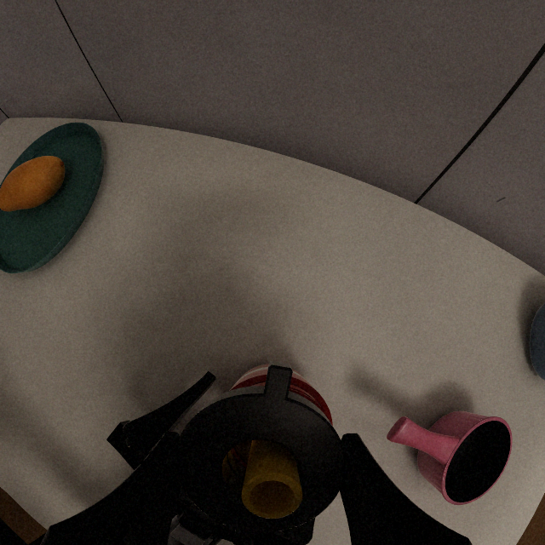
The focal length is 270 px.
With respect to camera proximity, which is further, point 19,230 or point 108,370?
point 19,230

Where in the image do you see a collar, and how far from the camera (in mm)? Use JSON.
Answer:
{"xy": [298, 421], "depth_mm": 90}

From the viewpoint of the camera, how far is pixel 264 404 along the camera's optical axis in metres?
0.091

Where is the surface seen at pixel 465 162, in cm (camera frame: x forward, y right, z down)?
(19.0, 17.4, -9.9)

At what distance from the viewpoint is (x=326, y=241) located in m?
0.250

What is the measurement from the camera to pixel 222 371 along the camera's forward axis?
0.724 feet

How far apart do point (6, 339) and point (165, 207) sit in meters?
0.274

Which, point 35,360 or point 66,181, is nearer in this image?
point 35,360

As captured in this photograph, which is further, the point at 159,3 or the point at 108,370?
the point at 108,370

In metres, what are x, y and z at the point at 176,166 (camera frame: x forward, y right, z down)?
(0.272, -0.105, -0.116)

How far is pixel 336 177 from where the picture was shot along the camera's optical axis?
0.268 meters

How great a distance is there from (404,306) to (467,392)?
123mm

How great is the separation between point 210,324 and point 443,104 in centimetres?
26.3

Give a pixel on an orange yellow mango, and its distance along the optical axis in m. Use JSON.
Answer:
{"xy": [14, 192], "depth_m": 0.212}

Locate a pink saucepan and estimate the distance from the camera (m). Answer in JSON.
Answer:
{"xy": [457, 467], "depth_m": 0.188}

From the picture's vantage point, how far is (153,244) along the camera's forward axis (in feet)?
0.817

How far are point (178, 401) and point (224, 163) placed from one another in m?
0.231

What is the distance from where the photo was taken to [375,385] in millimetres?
218

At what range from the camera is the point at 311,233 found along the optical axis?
25.2 cm

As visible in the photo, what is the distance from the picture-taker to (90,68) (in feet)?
0.680
